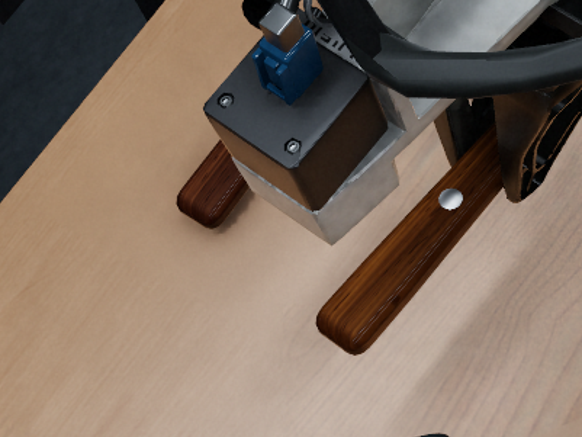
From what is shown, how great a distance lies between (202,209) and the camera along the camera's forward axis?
0.56 m

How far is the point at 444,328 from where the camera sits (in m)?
0.54

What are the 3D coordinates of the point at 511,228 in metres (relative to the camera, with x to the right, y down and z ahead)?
(0.074, 0.003, 0.548)

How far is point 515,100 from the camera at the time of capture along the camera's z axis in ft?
1.43

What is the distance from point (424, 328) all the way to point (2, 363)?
0.478ft

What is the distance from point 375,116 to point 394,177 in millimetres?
25

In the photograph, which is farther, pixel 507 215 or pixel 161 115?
pixel 161 115

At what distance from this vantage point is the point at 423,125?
1.310 feet

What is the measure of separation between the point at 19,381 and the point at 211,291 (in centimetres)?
7.2

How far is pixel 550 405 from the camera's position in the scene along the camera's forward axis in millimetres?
522

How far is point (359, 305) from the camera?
0.48 metres

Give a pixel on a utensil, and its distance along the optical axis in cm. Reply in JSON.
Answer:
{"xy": [388, 282], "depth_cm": 47.7}

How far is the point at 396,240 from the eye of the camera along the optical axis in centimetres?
48.3

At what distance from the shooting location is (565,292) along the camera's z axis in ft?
1.76

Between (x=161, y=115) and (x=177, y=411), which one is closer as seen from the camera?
(x=177, y=411)

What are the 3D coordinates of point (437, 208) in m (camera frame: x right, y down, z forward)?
(0.044, -0.003, 0.486)
